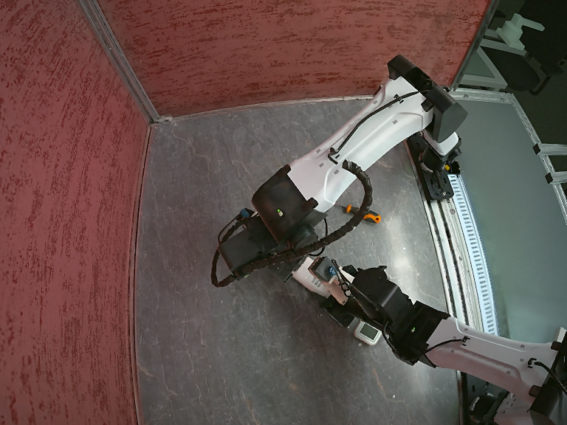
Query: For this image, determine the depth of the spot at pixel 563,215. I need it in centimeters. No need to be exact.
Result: Around 61 centimeters
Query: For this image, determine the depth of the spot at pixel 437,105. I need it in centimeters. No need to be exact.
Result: Around 26 centimeters
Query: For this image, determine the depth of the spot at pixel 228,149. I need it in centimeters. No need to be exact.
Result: Around 73 centimeters
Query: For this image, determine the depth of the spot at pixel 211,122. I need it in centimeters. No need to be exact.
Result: Around 77 centimeters
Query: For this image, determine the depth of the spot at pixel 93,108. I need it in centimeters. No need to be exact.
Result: Around 52 centimeters
